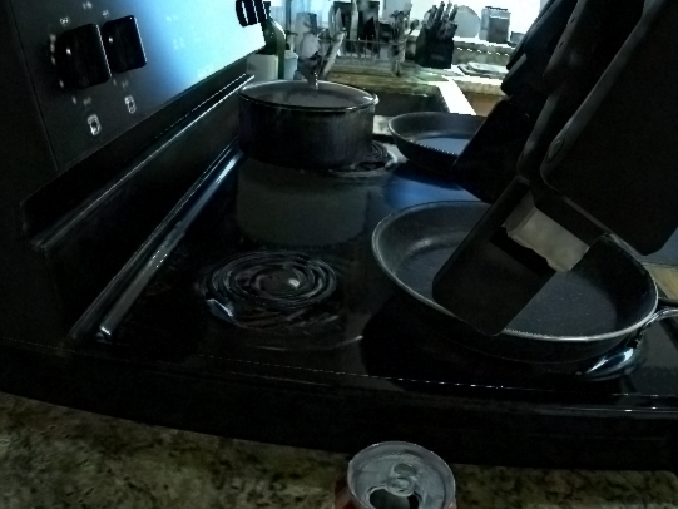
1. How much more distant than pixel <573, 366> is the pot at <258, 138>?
12.7in
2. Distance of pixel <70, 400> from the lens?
18.1in
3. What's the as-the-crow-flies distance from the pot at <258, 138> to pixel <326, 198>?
5.7in
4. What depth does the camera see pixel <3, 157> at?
14.5in
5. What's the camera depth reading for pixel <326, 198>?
31.4in
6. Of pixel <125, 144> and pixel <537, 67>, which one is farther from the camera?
pixel <125, 144>
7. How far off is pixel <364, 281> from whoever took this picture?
23.6in
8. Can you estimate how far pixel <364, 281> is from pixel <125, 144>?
10.8in
